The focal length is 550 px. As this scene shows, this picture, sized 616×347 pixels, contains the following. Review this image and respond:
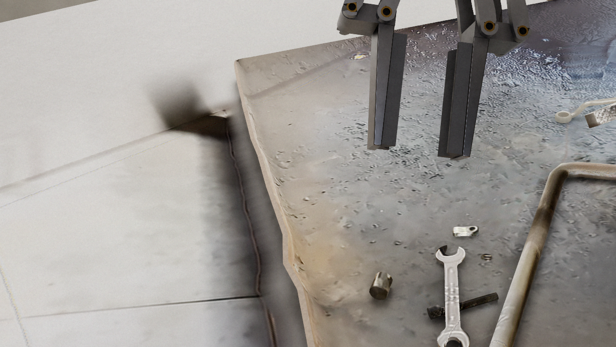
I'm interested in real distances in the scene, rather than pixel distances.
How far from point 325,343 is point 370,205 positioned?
0.552 ft

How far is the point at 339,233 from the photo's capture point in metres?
0.49

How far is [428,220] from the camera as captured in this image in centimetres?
48.2

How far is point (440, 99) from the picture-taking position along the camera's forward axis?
2.192 ft

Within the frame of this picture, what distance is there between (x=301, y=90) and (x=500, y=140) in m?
0.30

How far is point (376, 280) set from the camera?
16.30 inches

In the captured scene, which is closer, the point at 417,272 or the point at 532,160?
the point at 417,272

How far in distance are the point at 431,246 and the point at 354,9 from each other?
0.763ft

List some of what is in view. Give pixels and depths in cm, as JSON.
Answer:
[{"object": "small silver metal bracket", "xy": [460, 229], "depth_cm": 45.9}, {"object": "silver open end wrench", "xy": [452, 332], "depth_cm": 36.6}, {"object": "small dark bolt", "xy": [463, 306], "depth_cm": 39.0}]

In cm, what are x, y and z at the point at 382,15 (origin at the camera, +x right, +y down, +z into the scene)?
(3.9, -8.3, 29.1)

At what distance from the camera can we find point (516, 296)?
37.7 cm

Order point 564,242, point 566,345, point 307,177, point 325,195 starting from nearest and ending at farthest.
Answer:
1. point 566,345
2. point 564,242
3. point 325,195
4. point 307,177

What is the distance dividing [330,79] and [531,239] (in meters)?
0.43

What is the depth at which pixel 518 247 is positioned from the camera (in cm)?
43.5

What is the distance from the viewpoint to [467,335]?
0.36 meters

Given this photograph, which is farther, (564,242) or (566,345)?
(564,242)

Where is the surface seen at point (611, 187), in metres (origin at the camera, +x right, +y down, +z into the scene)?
(0.261, 0.012, 0.474)

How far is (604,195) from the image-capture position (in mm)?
467
